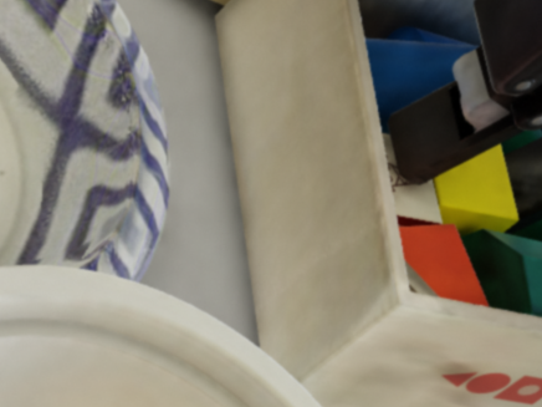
- How far off is the spot at (240, 325) from whoever took this picture?
- Maybe 21.1 inches.
- What's farther from the viewpoint: the spot at (282, 46) or the spot at (285, 388)?
- The spot at (282, 46) is further.
- How far into the scene is the spot at (486, 350), counting from the camera?
- The depth is 20.2 inches.
- How much distance lies between the spot at (285, 388) and the spot at (240, 325), point to point?
- About 3.4 inches apart.
- Q: distance between the spot at (330, 237) and the spot at (486, 350)?
- About 2.0 inches.
